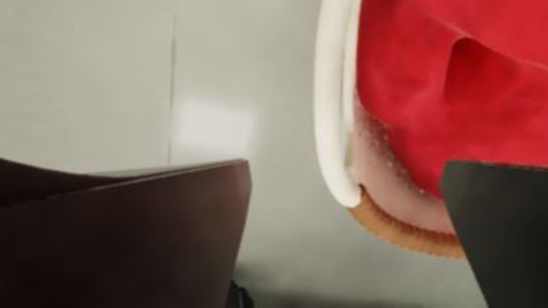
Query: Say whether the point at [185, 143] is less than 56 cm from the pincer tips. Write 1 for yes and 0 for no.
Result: 1
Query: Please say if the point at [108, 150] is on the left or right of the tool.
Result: left
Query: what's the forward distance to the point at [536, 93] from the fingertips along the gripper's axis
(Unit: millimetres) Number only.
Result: 74
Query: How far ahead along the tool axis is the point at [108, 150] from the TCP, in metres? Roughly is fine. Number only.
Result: 0.18
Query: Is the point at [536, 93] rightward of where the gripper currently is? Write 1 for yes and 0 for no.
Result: 1
